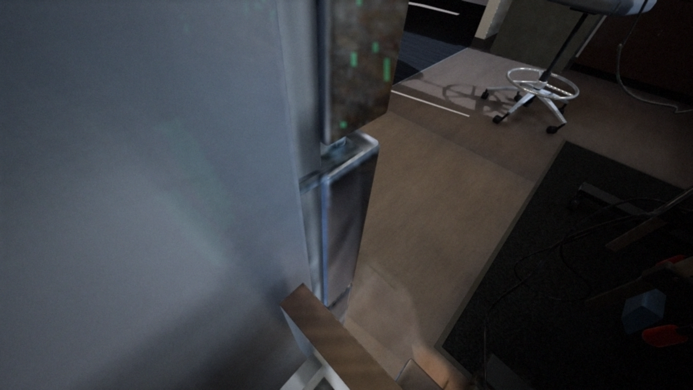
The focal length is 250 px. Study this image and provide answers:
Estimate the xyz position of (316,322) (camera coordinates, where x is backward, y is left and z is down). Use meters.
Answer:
(-0.145, 0.018, 0.075)

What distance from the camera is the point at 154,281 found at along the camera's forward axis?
90 millimetres

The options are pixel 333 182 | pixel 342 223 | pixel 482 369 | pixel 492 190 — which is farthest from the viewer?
pixel 492 190

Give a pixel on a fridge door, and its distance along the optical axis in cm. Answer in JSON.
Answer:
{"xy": [350, 92], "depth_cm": 11.2}

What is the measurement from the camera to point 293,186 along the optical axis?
0.392 feet

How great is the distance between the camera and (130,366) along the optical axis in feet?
0.348

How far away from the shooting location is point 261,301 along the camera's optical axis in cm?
16.5

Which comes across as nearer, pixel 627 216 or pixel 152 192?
pixel 152 192

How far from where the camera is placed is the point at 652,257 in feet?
3.734

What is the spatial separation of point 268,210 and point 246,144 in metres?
0.039

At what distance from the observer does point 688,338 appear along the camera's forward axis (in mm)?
914

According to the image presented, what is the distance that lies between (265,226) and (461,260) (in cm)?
113.9

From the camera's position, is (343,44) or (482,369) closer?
(343,44)

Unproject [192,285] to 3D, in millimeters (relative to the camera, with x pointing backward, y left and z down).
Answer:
(-106, 67, 39)

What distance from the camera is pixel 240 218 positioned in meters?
0.105

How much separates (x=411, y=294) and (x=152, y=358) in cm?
97.8

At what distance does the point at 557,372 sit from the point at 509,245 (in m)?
0.485

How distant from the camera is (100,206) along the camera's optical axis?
6.4 centimetres
